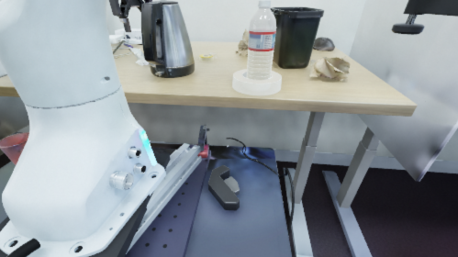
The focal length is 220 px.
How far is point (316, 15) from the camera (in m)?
0.624
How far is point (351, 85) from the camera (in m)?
0.599
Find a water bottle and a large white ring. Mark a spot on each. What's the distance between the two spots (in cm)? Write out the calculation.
Water bottle: at (264, 36), depth ≈ 49.4 cm
Large white ring: at (256, 89), depth ≈ 53.3 cm
Offset in the image plane ≈ 11.0 cm
Depth offset = 53.3 - 49.4 = 3.9 cm
Straight-line distance = sqrt(offset in the image plane^2 + depth offset^2) = sqrt(11.0^2 + 3.9^2) = 11.7 cm
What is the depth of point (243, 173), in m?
0.453
